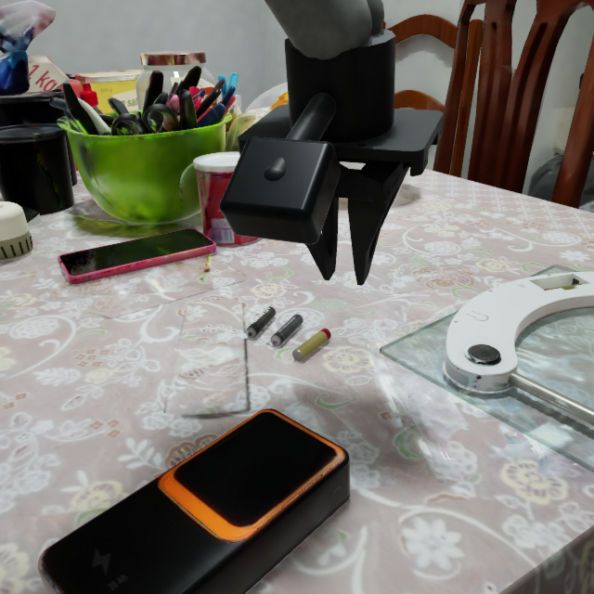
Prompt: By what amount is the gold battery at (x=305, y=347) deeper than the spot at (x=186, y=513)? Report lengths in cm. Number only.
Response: 18.0

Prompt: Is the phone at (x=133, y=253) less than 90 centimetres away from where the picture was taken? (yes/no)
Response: Yes

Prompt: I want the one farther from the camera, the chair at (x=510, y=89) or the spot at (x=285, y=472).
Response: chair at (x=510, y=89)

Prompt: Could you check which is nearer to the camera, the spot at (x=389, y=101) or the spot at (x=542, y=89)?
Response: spot at (x=389, y=101)

